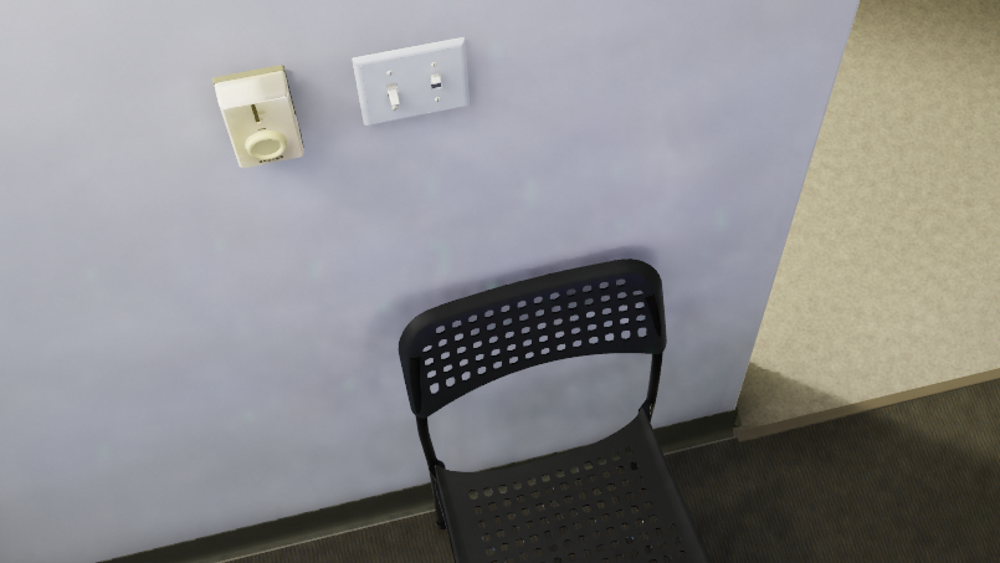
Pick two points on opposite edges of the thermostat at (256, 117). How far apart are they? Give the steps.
Physical size ≈ 6.9 cm
Edges: (226, 125), (294, 108)
Size in pixels = √((294 - 226)² + (125 - 108)²) = 70 px
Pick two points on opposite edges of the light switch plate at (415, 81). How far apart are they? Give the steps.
Physical size ≈ 11.5 cm
Edges: (358, 92), (466, 71)
Size in pixels = √((466 - 358)² + (92 - 71)²) = 110 px
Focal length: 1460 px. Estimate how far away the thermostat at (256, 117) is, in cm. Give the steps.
Distance = focal length · physical size / size in pixels = 1460 · 6.9 / 70 = 143.9 cm
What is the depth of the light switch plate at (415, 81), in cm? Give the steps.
Distance = focal length · physical size / size in pixels = 1460 · 11.5 / 110 = 152.6 cm
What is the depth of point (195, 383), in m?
1.983
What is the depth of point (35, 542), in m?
2.303
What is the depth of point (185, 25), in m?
1.357
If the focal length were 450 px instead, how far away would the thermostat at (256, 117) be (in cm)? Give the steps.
Distance = focal length · physical size / size in pixels = 450 · 6.9 / 70 = 44.4 cm
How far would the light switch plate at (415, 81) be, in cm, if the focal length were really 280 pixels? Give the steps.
Distance = focal length · physical size / size in pixels = 280 · 11.5 / 110 = 29.3 cm
